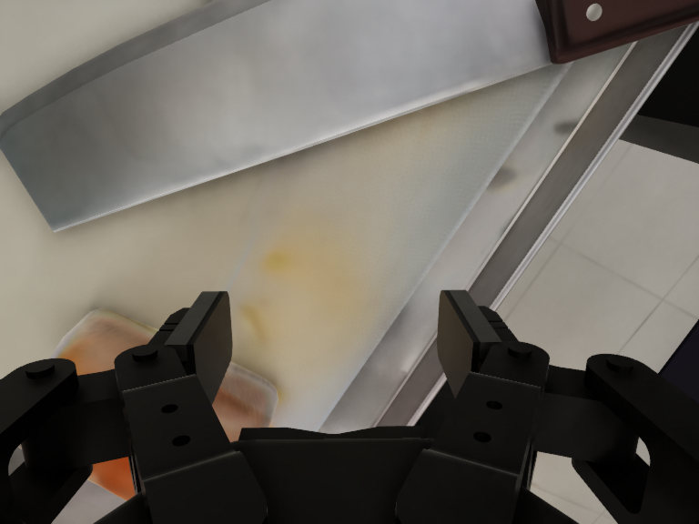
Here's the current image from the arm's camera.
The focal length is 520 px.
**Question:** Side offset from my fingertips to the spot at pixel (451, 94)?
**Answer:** Something like 4.4 centimeters right.

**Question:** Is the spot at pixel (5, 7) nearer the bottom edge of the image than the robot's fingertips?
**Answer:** No.

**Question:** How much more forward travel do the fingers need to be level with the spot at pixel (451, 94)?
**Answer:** 6.4 centimeters ahead.

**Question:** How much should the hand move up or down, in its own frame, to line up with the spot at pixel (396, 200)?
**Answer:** I'd say 2.2 centimeters up.

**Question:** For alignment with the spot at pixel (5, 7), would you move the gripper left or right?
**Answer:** Confirmed: left.

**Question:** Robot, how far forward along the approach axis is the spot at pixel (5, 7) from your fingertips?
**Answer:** Roughly 6.8 centimeters ahead of the tips.

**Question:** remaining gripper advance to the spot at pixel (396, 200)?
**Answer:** Roughly 7.6 centimeters ahead of the tips.

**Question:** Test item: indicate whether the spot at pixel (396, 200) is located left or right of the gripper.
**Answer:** The answer is right.

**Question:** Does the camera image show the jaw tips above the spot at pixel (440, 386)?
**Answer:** Yes.

